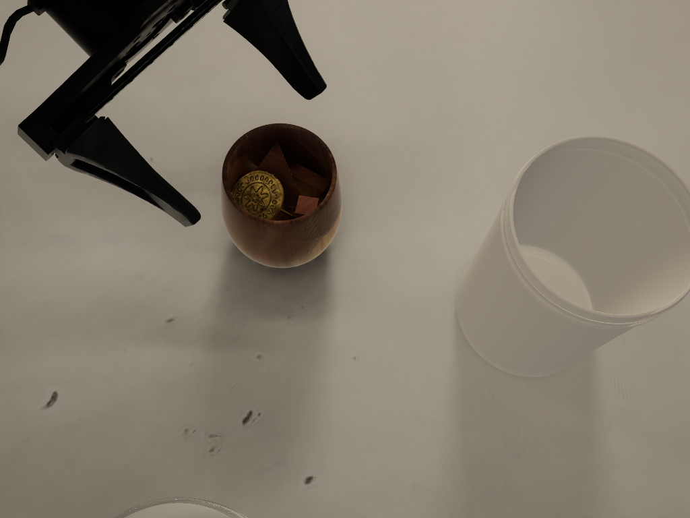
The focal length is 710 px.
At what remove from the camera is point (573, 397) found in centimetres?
45.3

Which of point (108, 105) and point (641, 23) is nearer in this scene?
point (108, 105)

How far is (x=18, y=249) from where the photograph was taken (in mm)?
470

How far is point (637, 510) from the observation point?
0.431 meters

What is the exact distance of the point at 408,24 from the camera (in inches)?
21.75

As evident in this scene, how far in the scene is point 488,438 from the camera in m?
0.441

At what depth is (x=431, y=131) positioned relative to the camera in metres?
0.519

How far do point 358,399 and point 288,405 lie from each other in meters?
0.043

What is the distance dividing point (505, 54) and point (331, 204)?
0.225 meters

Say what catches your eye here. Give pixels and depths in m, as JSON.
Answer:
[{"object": "plastic cup", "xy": [622, 262], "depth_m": 0.424}]

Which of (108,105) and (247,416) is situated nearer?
(247,416)

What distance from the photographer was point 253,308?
0.464 meters

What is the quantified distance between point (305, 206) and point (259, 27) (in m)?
0.104

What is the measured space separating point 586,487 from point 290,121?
31.4 cm

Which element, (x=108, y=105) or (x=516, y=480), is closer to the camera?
(x=516, y=480)

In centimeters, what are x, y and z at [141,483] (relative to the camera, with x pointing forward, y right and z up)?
(42.1, -12.0, -13.3)

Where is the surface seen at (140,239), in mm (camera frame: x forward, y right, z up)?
(477, -137, 13)

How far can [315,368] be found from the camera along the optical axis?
0.451 meters
